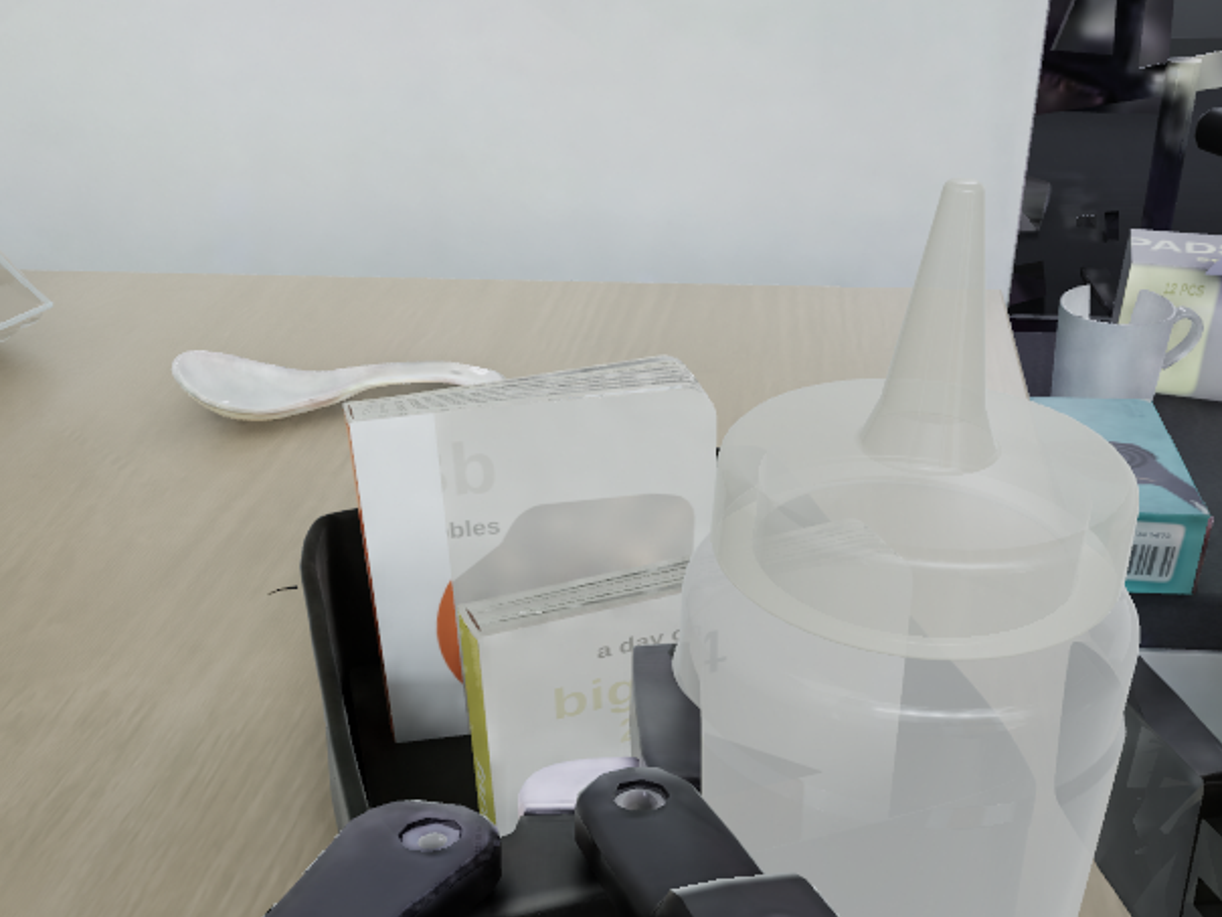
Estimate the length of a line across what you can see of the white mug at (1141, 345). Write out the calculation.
Actual size ≈ 9.2 cm
Endpoints: (1056, 340), (1193, 349)
Size in the image = sqrt((1193 - 1056)^2 + (349 - 340)^2) = 137 px
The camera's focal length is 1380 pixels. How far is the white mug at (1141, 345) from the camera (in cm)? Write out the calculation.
Distance = focal length * actual size / size in the image = 1380 * 9.2 / 137 = 92.7 cm
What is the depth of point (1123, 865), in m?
0.150
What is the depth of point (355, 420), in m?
0.328
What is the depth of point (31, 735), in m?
0.409
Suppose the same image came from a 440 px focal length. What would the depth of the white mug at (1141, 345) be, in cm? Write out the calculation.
Distance = focal length * actual size / size in the image = 440 * 9.2 / 137 = 29.5 cm
